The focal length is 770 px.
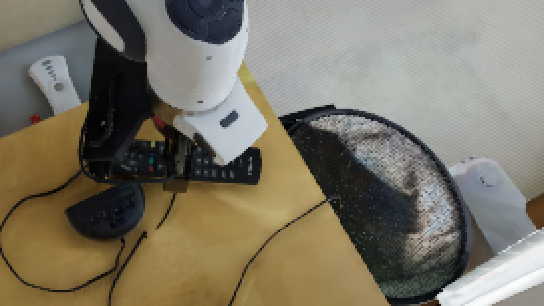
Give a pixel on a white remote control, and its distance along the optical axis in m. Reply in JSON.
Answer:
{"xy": [56, 78], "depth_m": 1.193}

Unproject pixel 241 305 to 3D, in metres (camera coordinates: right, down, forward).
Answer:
(-0.038, 0.180, 0.921)

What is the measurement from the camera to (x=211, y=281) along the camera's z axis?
36.42 inches

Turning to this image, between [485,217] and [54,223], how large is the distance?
899mm

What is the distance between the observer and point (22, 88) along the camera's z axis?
121.6 cm

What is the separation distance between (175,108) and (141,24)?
10.0 cm

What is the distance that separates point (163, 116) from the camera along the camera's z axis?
760 millimetres

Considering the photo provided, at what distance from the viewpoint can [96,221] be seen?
0.88 m

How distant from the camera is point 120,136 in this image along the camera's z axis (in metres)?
0.76

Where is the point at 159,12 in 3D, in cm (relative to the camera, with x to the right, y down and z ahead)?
(-9.3, -11.6, 62.8)

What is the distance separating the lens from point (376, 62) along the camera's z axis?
1.97m

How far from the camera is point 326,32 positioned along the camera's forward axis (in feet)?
6.50

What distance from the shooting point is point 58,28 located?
1.27 meters
